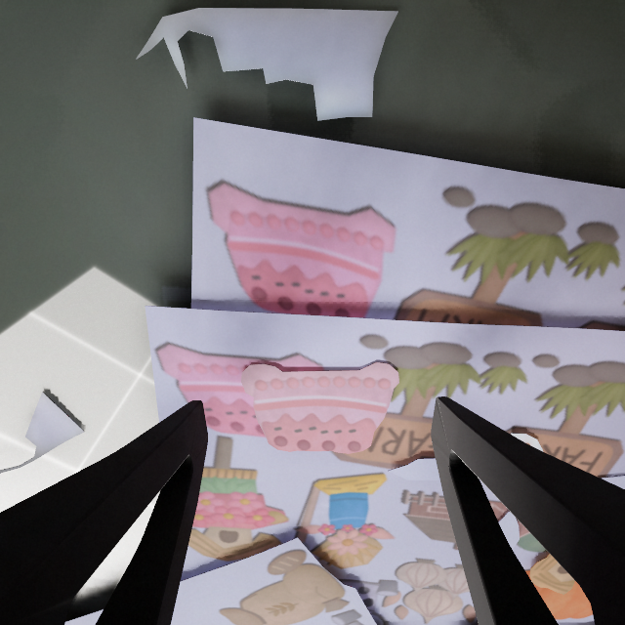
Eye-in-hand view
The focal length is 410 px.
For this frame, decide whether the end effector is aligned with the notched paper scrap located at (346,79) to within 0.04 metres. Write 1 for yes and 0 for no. 0
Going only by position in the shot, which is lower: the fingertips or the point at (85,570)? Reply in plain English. In the shot, the point at (85,570) appears lower than the fingertips.
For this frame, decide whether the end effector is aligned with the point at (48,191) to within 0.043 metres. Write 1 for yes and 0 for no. 0
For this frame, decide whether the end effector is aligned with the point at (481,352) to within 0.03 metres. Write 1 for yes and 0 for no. 0
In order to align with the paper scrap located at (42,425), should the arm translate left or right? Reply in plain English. In the photo, the paper scrap located at (42,425) is found to the left of the gripper.
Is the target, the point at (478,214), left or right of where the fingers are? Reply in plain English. The side of the gripper that the point at (478,214) is on is the right.
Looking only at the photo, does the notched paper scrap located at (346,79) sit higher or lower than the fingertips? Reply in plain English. The notched paper scrap located at (346,79) is higher in the photo.
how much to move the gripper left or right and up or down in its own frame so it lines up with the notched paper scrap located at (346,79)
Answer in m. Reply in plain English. To center the notched paper scrap located at (346,79) on the tool axis, the gripper moves 0.006 metres to the right and 0.082 metres up.
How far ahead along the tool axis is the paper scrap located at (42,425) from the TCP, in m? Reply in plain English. Ignoring sideways offset, the paper scrap located at (42,425) is ahead of the fingertips along the tool axis by 0.016 metres.
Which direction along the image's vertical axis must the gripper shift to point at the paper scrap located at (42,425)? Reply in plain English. For the fingers to point right at the paper scrap located at (42,425), the wrist-cam view says move down.
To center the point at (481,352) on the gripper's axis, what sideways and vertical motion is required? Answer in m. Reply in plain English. Aligning the claw with the point at (481,352) in the end effector's frame takes 0.047 metres to the right and 0.014 metres up.
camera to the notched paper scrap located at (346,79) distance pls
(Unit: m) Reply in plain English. Judging by eye, the notched paper scrap located at (346,79) is 0.092 metres from the camera.
